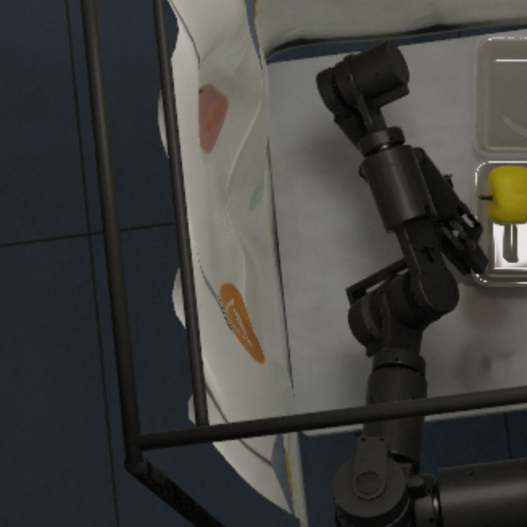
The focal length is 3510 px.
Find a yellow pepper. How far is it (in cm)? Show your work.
Pixel: (505, 184)
Edges: (516, 165), (516, 225)
Apparent size = 225 - 165 = 60 px
Physical size ≈ 7.7 cm
Distance = focal length · physical size / apparent size = 3510 · 7.7 / 60 = 450.4 cm
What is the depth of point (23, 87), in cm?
543.3
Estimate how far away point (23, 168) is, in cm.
540.8
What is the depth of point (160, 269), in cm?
536.3
